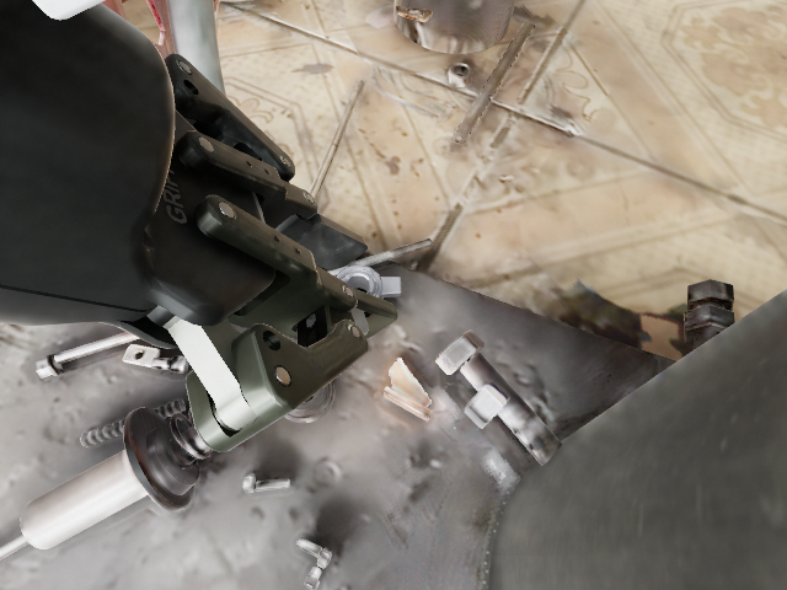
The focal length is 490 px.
**Question:** In the real world, how long is the cream angled bracket at (x=416, y=405)?
**Answer:** 25mm

